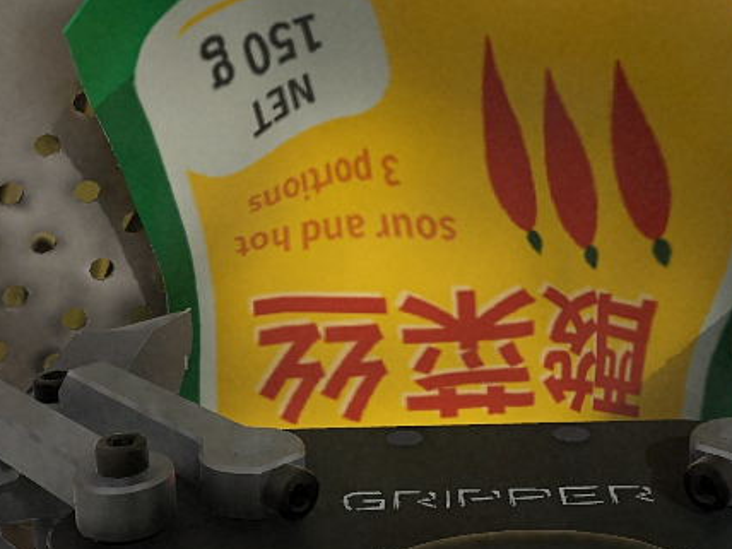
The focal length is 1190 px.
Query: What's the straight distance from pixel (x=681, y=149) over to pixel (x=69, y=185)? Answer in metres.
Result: I'd say 0.120 metres.
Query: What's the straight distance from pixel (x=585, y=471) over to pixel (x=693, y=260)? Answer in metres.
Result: I'd say 0.095 metres.
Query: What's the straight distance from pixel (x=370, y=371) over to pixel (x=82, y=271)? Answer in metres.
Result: I'd say 0.064 metres.
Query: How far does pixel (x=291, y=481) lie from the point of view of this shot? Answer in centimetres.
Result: About 12.0 centimetres.
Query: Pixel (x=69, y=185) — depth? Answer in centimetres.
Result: The camera is 24.1 centimetres from pixel (x=69, y=185).
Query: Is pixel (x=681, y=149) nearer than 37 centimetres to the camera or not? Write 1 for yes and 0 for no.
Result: 1
